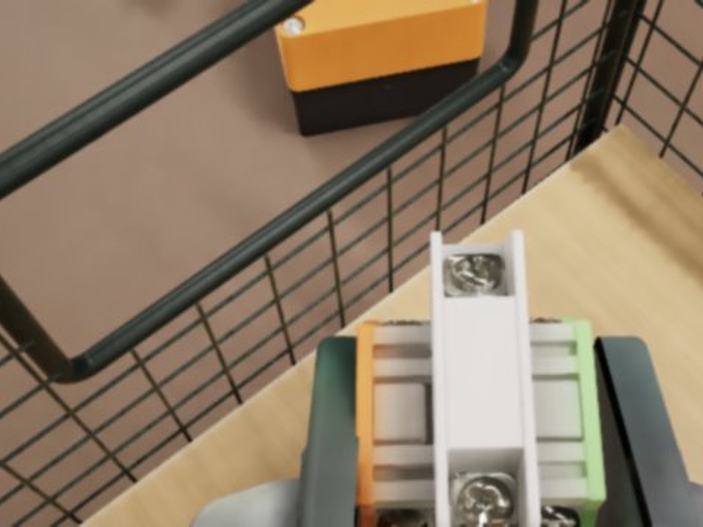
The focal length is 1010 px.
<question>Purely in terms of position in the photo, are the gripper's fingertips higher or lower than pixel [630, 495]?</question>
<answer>Higher.</answer>
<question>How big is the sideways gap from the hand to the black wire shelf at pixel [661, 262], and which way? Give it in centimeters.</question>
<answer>Right by 4.2 centimeters.</answer>
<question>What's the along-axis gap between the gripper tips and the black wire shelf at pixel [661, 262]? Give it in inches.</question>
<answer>2.4 inches.</answer>
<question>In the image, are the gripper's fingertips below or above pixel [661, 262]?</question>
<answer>Below.</answer>
